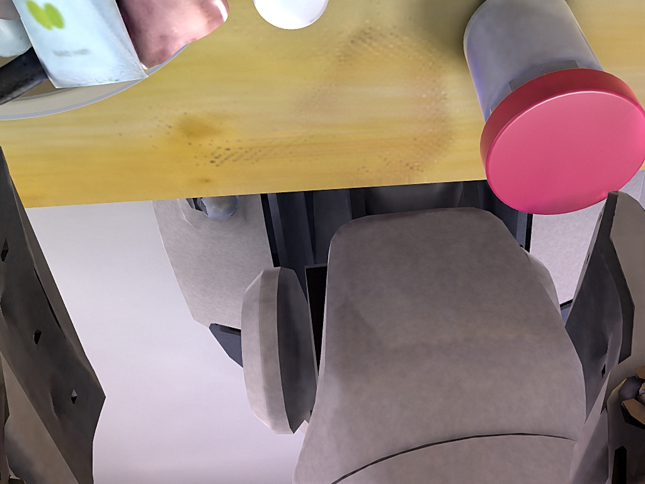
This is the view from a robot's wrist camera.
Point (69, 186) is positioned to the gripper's left.
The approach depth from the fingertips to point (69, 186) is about 21.3 centimeters.
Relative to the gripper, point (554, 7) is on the right.
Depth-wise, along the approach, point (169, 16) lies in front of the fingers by 14.3 centimeters.
